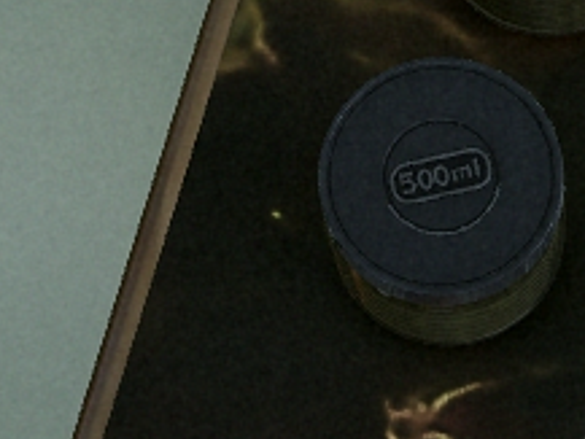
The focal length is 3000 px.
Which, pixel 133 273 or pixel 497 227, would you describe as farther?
pixel 497 227

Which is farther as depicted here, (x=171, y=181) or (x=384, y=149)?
(x=384, y=149)

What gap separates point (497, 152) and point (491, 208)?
0.068ft

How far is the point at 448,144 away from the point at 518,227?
4.0 centimetres

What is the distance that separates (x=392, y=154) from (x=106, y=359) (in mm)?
621

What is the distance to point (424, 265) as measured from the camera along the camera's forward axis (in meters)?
1.07

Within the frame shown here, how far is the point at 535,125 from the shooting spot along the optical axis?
1075mm

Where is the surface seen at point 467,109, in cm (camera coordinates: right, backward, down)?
(6.3, -107.8, -4.0)

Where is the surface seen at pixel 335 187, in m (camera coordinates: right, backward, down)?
(0.015, -1.076, -0.012)

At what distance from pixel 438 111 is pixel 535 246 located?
0.06 metres

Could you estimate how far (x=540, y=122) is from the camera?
1.07 meters

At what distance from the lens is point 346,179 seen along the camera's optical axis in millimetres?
1076

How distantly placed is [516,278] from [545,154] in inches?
1.81

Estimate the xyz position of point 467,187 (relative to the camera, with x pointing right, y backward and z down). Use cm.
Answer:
(6.3, -107.2, -1.2)

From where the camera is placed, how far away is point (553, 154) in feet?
3.51

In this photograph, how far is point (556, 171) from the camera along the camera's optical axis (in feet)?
3.51

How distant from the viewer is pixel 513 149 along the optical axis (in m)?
1.07

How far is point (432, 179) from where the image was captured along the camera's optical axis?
1.07 metres

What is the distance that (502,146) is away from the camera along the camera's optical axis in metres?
1.07

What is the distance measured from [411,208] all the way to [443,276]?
2.7 cm

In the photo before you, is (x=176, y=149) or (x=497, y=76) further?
(x=497, y=76)
